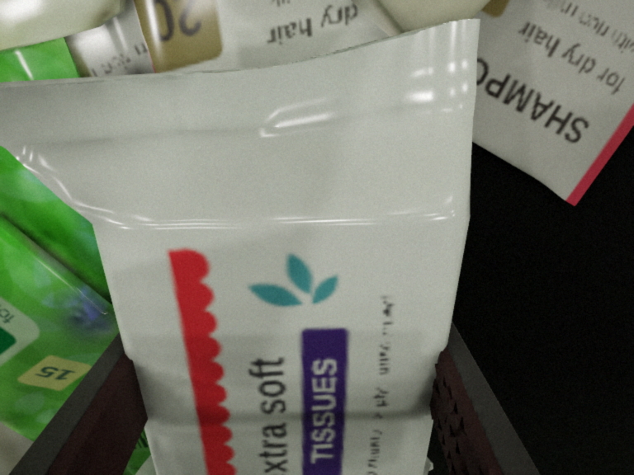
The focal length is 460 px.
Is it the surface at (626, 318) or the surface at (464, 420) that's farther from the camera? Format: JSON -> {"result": "surface at (626, 318)"}
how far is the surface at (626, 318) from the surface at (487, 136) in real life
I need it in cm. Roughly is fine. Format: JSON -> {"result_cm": 12}
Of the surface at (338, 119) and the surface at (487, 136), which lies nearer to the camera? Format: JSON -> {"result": "surface at (338, 119)"}
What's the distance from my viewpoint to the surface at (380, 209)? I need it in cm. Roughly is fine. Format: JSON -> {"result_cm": 9}
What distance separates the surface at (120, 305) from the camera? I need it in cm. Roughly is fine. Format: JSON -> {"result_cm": 10}
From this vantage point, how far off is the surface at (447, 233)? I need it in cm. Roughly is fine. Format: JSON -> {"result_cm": 9}
